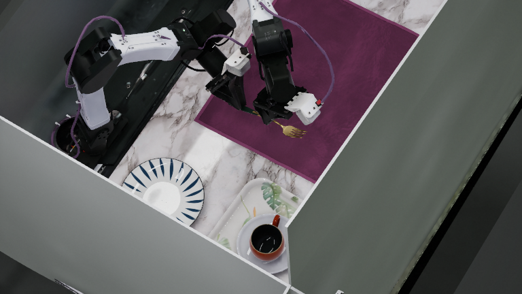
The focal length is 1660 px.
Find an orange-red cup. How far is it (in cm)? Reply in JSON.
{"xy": [272, 240], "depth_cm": 389.3}
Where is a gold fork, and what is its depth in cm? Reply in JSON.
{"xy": [287, 129], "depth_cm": 388.0}
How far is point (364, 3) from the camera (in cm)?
416.7
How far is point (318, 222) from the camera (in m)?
2.812
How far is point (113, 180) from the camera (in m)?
3.995
